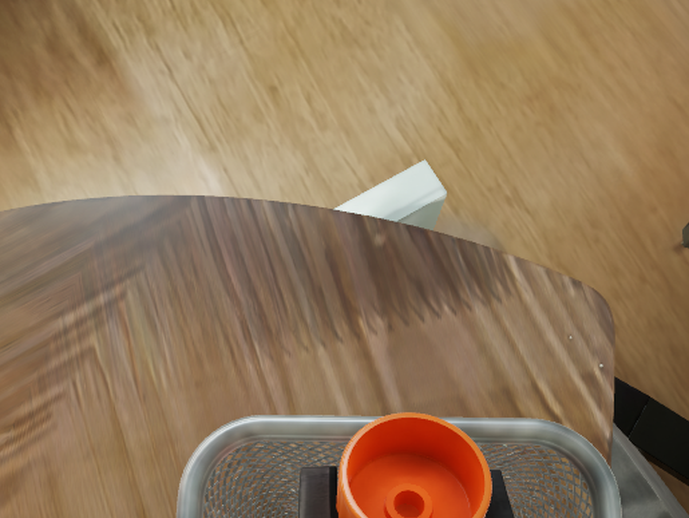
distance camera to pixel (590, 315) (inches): 13
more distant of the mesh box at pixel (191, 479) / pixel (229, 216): pixel (229, 216)
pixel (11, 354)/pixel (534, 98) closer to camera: pixel (11, 354)
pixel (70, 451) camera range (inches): 12
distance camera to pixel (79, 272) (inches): 13
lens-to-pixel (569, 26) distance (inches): 62
